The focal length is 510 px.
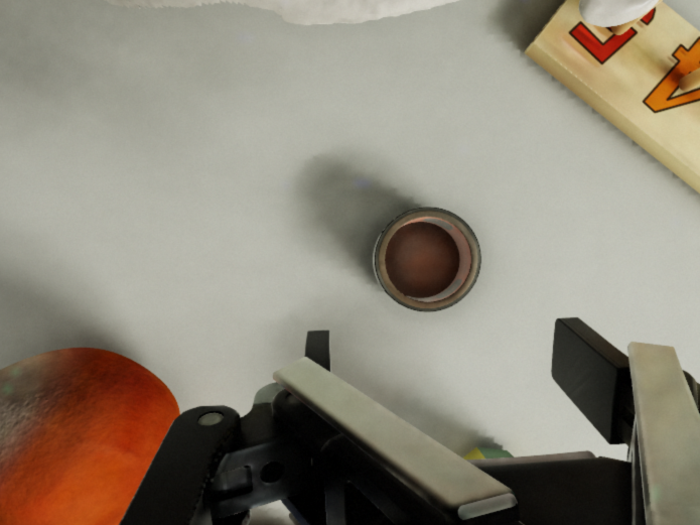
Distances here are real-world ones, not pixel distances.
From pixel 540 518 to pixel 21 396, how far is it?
7.06 inches

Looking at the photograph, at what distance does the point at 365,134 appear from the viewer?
24.9 cm

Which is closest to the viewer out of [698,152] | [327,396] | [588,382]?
[327,396]

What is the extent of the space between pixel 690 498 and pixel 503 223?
0.609ft

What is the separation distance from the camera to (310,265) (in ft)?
0.817

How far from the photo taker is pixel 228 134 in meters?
0.249

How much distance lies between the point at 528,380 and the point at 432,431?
5.3 centimetres

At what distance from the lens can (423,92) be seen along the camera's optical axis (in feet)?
0.816

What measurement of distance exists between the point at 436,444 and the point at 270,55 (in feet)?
0.710

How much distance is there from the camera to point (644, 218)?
0.814 ft

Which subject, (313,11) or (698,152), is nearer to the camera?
(313,11)

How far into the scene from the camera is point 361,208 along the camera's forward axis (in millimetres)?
249

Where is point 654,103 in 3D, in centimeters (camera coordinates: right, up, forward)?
(14.1, 7.4, 23.5)

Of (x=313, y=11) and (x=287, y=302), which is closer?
(x=313, y=11)

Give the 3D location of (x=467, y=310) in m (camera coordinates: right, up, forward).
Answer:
(0.057, -0.024, 0.249)

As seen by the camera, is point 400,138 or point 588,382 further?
point 400,138

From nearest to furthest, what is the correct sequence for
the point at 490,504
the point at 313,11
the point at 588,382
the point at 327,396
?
the point at 490,504 < the point at 327,396 < the point at 588,382 < the point at 313,11

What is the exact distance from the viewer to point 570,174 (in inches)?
9.77

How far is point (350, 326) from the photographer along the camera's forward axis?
0.249 meters

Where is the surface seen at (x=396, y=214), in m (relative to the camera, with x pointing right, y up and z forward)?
(0.023, 0.023, 0.249)

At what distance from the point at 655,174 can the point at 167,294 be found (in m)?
0.244

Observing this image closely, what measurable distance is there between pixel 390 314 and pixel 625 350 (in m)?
0.117

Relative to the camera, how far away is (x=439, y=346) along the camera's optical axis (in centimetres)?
24.9
